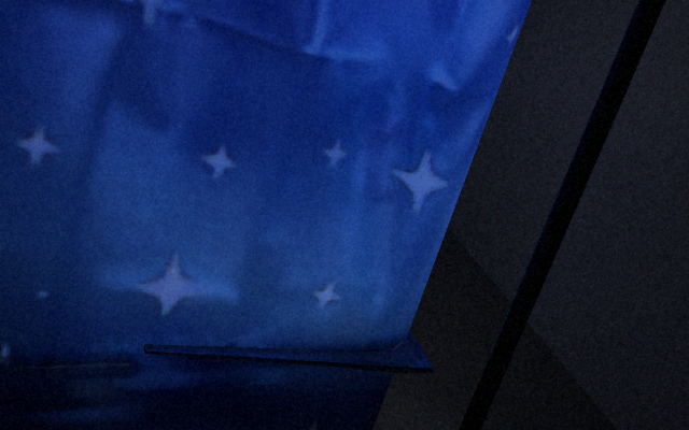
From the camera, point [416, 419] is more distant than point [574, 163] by 135.6 centimetres.
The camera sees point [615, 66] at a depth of 69.5 centimetres.
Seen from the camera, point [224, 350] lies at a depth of 78.9 centimetres.
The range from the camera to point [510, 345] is 79.7 centimetres.
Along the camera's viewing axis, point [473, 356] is 250.9 centimetres out.
